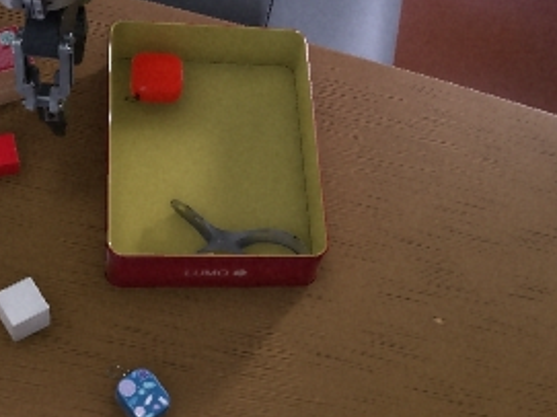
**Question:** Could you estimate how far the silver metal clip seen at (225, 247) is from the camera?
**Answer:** about 89.2 centimetres

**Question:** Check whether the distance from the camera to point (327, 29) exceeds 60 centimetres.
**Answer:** yes

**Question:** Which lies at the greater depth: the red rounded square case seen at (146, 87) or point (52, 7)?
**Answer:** the red rounded square case seen at (146, 87)

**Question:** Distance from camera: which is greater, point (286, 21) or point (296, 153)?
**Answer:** point (286, 21)

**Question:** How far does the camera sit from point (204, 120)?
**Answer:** about 97.9 centimetres

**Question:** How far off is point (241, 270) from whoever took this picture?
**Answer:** about 87.6 centimetres

